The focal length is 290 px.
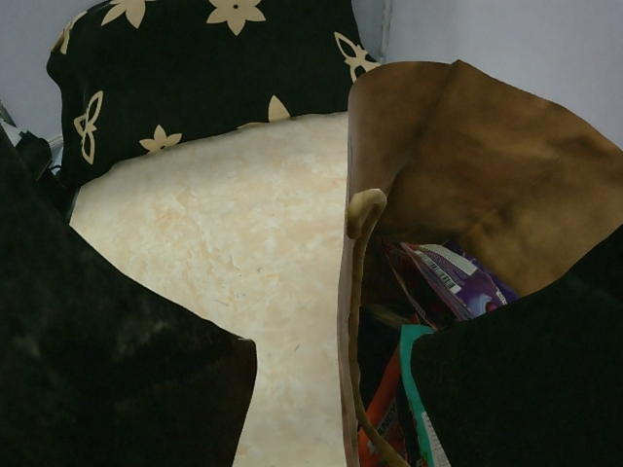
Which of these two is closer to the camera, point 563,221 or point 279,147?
point 563,221

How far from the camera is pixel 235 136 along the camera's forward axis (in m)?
0.496

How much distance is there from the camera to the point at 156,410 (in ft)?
0.092

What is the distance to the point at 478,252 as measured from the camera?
273mm

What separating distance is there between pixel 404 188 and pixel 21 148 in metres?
0.558

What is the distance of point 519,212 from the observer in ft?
0.686

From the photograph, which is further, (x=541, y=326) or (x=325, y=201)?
(x=325, y=201)

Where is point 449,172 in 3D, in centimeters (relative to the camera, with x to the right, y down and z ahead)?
(10.4, -4.6, 20.2)

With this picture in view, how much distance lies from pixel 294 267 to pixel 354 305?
0.232m

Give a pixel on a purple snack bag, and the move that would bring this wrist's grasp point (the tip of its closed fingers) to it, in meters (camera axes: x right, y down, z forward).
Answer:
(477, 287), offset (0.101, 0.007, 0.088)

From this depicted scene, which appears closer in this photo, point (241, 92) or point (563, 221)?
point (563, 221)

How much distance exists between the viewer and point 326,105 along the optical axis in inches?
19.81

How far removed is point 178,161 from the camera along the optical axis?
466 mm

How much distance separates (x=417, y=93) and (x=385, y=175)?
0.062m

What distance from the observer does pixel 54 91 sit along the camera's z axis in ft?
1.588

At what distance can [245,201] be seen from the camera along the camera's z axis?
0.410 m

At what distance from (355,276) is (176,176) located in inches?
16.71

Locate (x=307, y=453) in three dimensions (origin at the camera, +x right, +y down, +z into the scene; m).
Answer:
(-0.004, 0.219, 0.235)
